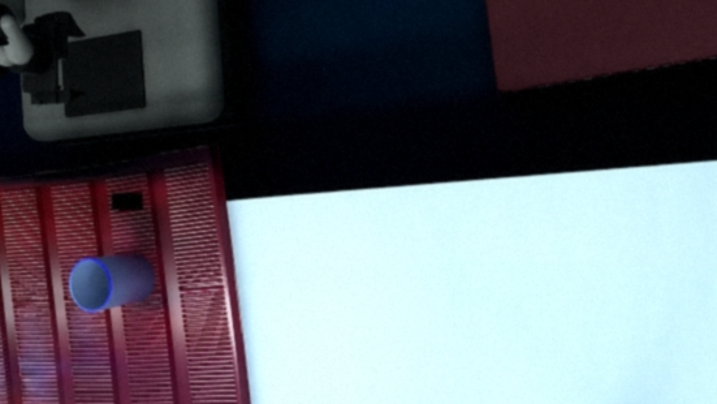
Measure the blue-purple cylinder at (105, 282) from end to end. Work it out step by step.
Actual size ≈ 10.5 cm
Endpoints: (70, 287), (154, 276)
Size in pixels = sqrt((154 - 70)^2 + (287 - 276)^2) = 85 px
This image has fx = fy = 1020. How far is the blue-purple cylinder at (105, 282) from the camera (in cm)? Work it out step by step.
Depth = focal length * actual size / size in pixels = 1020 * 10.5 / 85 = 126.0 cm
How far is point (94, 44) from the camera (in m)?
2.022
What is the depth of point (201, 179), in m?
1.233
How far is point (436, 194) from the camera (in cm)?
109.5
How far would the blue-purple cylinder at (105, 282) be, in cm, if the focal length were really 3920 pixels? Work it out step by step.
Depth = focal length * actual size / size in pixels = 3920 * 10.5 / 85 = 484.2 cm
